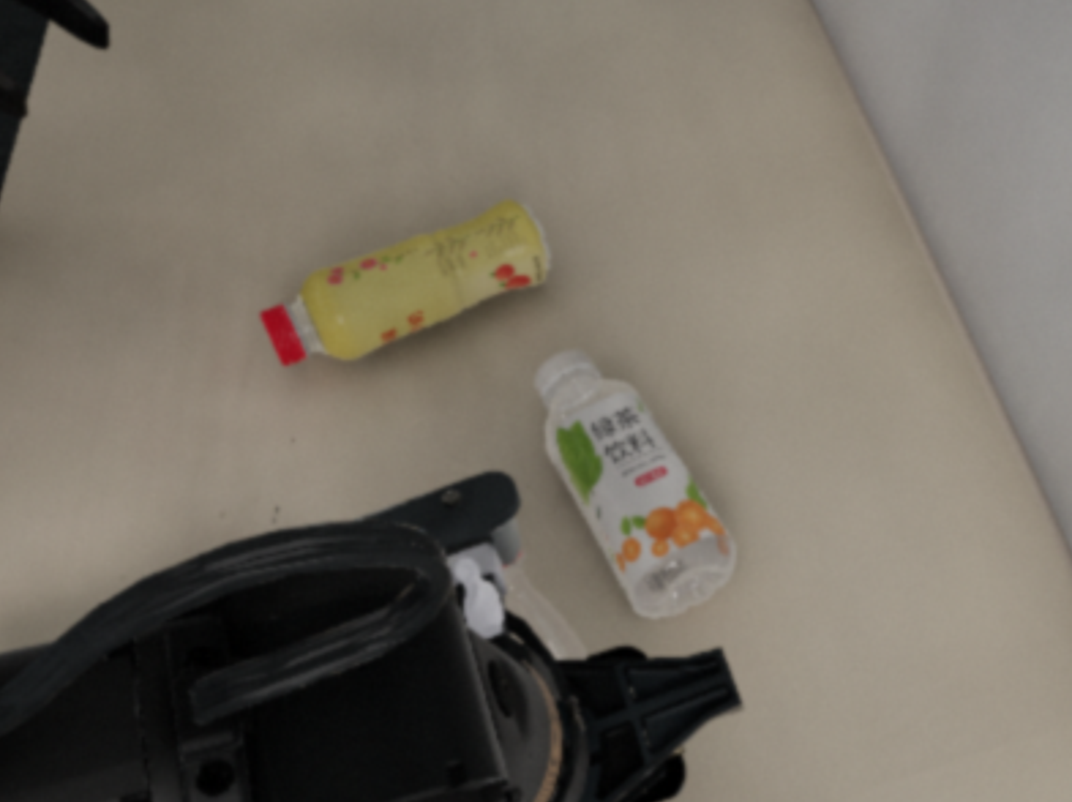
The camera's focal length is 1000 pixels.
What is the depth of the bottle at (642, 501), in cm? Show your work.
Physical size ≈ 16.5 cm
Edge pixels: (570, 368), (698, 602)
Size in pixels = √((698 − 570)² + (602 − 368)²) = 267 px
Depth = focal length × physical size / size in pixels = 1000 × 16.5 / 267 = 61.8 cm
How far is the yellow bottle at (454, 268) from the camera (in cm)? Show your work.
Physical size ≈ 17.8 cm
Edge pixels: (289, 331), (545, 235)
Size in pixels = √((545 − 289)² + (331 − 235)²) = 273 px
Depth = focal length × physical size / size in pixels = 1000 × 17.8 / 273 = 65.2 cm
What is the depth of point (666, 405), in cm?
67.6
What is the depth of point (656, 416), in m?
0.670
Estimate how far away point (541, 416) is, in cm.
66.7
